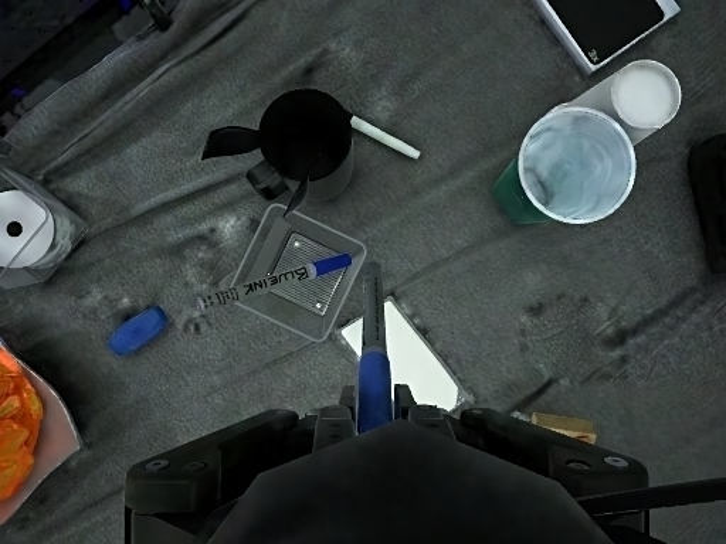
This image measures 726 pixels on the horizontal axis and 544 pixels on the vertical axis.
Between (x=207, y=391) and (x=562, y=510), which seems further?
(x=207, y=391)

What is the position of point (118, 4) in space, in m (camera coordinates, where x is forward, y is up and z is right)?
(0.469, 0.306, -0.280)

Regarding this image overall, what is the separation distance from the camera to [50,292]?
0.45 m

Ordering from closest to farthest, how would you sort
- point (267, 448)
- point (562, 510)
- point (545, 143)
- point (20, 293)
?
point (562, 510), point (267, 448), point (545, 143), point (20, 293)

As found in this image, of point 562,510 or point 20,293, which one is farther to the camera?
point 20,293

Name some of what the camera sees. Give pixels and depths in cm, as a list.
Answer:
- orange filled bowl (53, 429): 44.3 cm
- blue capped marker (369, 333): 23.3 cm
- green cup (553, 186): 45.1 cm
- clear square box (34, 257): 40.1 cm

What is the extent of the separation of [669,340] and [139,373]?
59.5cm

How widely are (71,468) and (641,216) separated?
0.70 metres

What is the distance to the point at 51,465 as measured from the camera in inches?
16.09

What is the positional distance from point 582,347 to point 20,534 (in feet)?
2.14

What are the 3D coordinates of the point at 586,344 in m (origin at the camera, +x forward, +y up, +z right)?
(0.460, -0.082, 0.250)

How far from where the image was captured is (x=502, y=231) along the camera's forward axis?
464mm

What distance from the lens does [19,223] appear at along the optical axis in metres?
0.43

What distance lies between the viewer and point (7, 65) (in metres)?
0.45

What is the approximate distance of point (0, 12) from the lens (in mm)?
449

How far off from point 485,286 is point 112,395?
43.1 centimetres

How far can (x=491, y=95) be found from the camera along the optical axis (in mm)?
466

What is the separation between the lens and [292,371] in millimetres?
457
